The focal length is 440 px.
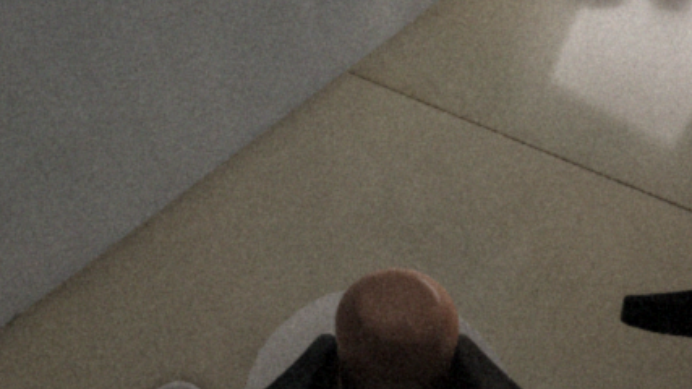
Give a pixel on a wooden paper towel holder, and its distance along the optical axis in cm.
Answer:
[407,347], 8.0 cm

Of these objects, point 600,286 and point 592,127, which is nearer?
point 600,286

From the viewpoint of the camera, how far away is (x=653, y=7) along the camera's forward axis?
908 millimetres

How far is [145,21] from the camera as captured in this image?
47.4cm

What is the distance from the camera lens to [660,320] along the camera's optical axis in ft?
0.68

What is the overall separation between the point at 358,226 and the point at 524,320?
0.23 m

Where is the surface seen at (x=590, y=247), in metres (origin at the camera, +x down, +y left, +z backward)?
(0.066, -0.305, -0.514)

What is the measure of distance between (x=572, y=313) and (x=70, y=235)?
1.849 ft

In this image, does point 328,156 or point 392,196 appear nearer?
point 392,196

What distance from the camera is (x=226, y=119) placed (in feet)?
2.03

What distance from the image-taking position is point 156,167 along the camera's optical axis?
56.3 cm

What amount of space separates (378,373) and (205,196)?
1.845 feet

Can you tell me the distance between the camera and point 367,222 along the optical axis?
56.2cm

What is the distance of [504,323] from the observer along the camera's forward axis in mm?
458

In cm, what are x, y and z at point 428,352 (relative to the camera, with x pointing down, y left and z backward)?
(3.0, -1.6, -8.0)

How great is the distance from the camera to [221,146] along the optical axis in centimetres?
63.4

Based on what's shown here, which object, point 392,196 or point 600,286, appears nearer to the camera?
point 600,286

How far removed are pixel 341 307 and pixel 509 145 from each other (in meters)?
0.61
